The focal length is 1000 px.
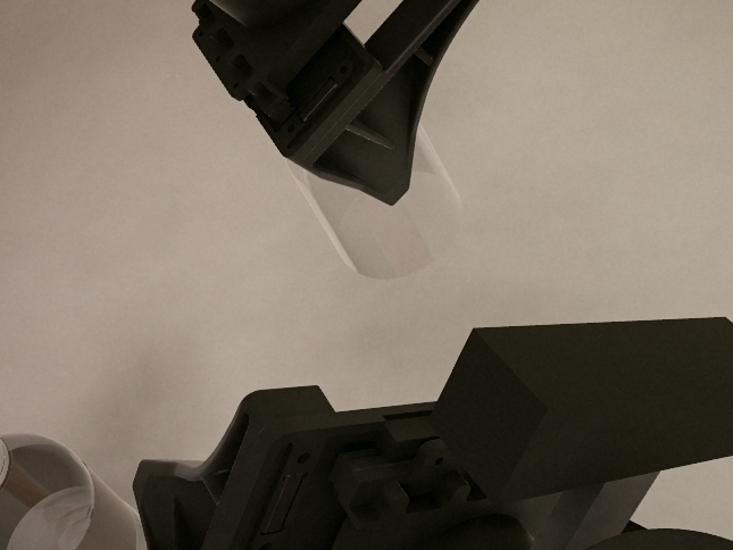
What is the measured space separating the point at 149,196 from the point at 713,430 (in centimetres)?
44.6

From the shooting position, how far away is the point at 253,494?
235 mm

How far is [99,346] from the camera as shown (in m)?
0.564

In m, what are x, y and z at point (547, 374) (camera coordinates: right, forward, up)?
(0.036, 0.194, -0.020)

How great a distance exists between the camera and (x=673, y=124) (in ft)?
1.973

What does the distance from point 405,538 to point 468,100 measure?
16.55 inches

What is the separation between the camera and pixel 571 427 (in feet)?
0.631

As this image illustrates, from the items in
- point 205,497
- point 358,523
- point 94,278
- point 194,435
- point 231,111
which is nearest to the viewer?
point 358,523

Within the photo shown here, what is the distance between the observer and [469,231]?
1.895 feet

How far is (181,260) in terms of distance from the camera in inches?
23.12

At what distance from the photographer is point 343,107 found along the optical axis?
14.67 inches

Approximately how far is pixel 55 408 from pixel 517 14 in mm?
378

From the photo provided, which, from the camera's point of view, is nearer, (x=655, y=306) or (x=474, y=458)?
(x=474, y=458)

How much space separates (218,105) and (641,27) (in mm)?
278

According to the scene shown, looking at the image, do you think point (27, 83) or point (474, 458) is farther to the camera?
point (27, 83)

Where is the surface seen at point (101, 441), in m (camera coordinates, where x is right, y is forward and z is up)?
(-0.138, 0.535, -0.087)

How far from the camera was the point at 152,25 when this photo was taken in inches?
26.94

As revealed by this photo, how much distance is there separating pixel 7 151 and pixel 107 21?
4.60 inches

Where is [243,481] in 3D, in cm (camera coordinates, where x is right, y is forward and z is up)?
(-2.9, 23.7, -4.8)

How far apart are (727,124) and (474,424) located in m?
0.462

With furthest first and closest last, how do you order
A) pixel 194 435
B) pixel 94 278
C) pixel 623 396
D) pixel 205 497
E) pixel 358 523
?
1. pixel 94 278
2. pixel 194 435
3. pixel 205 497
4. pixel 358 523
5. pixel 623 396

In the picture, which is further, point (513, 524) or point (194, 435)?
point (194, 435)

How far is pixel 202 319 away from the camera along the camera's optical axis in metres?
0.566
